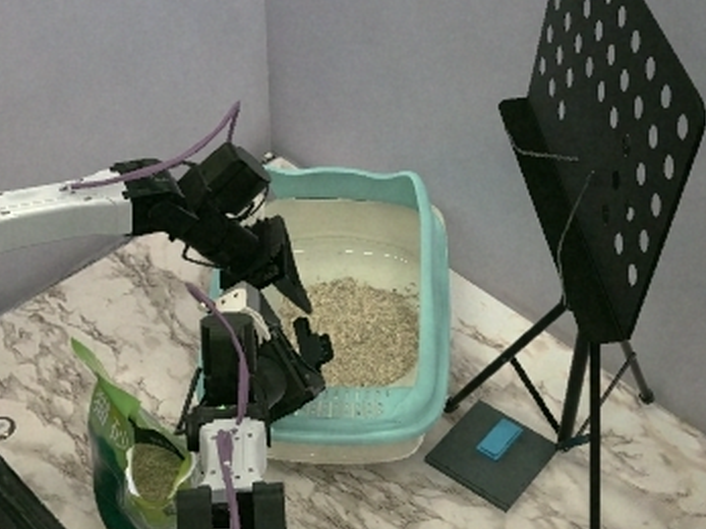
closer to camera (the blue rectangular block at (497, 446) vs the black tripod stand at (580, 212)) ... black tripod stand
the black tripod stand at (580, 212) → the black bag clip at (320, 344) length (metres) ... 0.4
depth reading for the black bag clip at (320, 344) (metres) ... 1.4
